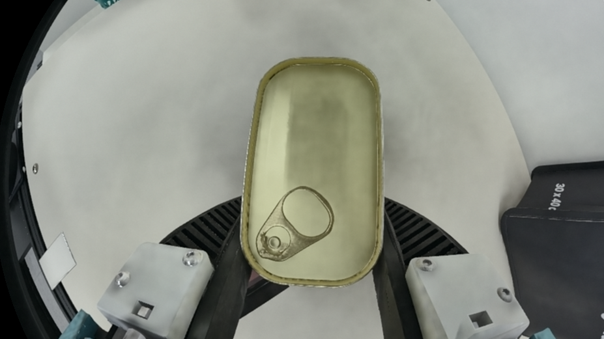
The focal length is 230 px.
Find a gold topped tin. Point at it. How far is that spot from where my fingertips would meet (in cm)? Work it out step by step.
Where the fingertips would meet: at (315, 210), depth ≈ 12.9 cm
Gold topped tin: at (326, 210), depth ≈ 8.9 cm
Forward = object depth − fingertip depth = 8.9 − 12.9 = -4.0 cm
Right of the fingertips ≈ 0.7 cm
Down from the fingertips ≈ -0.3 cm
Distance = √(forward² + right² + down²) = √((-4.0)² + 0.7² + (-0.3)²) = 4.1 cm
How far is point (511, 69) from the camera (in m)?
0.224
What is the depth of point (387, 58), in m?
0.211
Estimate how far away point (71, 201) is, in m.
0.118
